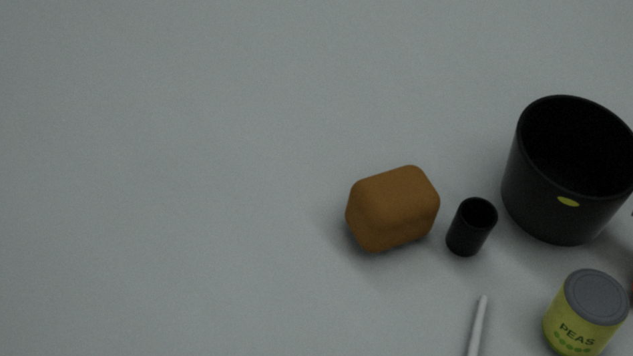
I wonder if the green can seen at (576, 302) is further away from the camera than the black toy pot seen at (577, 153).
(a) No
(b) Yes
(a)

Give me the difference in range between point (584, 9) and the black beaker seen at (463, 235), the first being farther.
(a) 85 millimeters
(b) 217 millimeters
(c) 136 millimeters
(d) 54 millimeters
(b)

depth of the toy loaf seen at (369, 208)
(a) 3245 millimeters
(b) 1481 millimeters
(c) 676 millimeters
(c)

I'd like the distance from the camera to point (57, 202).
(a) 428 millimeters
(b) 701 millimeters
(c) 160 millimeters
(d) 261 millimeters
(b)

Camera-to-point (128, 228) range?
(a) 1383 millimeters
(b) 695 millimeters
(c) 2751 millimeters
(b)

